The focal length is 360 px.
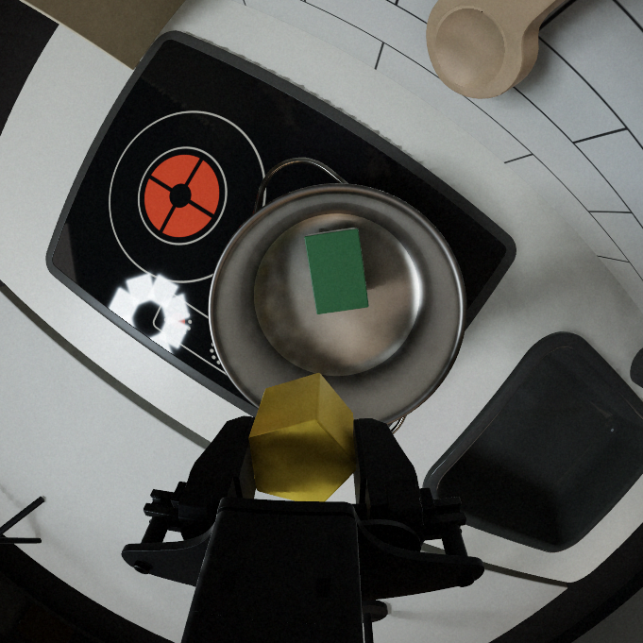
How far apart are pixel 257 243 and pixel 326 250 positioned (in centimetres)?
4.8

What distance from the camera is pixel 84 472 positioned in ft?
1.351

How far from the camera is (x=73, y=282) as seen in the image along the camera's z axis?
0.215 metres

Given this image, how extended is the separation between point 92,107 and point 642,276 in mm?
387

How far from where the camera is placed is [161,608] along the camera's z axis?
0.507 m

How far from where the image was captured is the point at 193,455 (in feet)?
1.277

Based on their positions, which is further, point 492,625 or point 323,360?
point 492,625

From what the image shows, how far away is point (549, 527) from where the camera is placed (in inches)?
11.67

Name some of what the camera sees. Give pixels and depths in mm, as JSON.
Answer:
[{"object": "yellow block", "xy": [309, 465], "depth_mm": 119}, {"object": "green block", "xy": [329, 282], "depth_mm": 170}, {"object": "wooden spoon", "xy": [478, 47], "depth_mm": 80}]

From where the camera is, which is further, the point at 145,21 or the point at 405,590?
the point at 145,21

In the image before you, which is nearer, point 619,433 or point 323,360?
point 323,360

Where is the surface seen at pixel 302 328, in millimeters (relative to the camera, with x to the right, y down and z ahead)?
(-11, 4, 217)

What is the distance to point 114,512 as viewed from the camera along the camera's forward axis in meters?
0.430

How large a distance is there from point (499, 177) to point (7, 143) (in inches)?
14.64

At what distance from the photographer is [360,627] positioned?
0.136ft

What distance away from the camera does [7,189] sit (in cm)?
20.1

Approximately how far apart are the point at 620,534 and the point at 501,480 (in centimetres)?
21.3

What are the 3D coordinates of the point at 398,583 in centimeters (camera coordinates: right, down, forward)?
(1.9, 6.8, 7.6)
